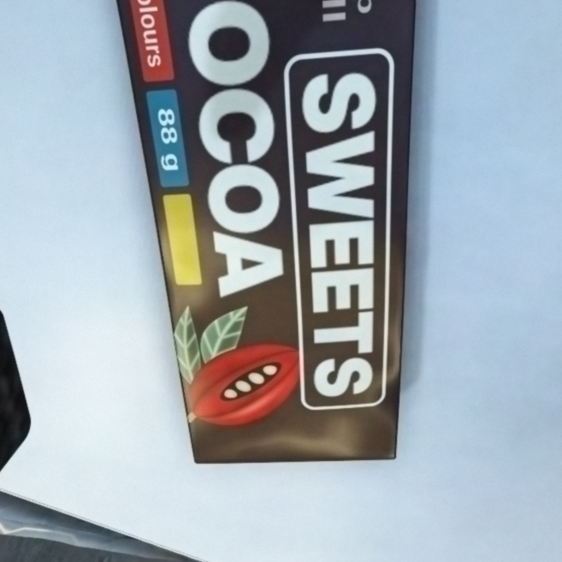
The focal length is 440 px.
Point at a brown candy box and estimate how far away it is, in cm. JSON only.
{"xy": [283, 187], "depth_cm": 10.5}
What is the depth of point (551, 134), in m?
0.121
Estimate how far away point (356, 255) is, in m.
0.112
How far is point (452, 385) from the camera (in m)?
0.151
